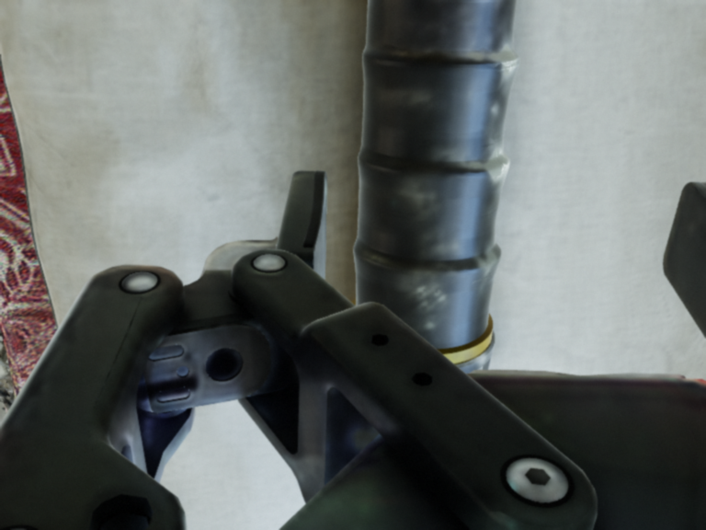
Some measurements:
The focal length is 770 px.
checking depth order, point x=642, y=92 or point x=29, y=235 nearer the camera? point x=642, y=92
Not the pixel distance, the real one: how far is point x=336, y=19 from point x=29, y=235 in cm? roughly 20.4 centimetres
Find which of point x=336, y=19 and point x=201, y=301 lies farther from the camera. point x=336, y=19
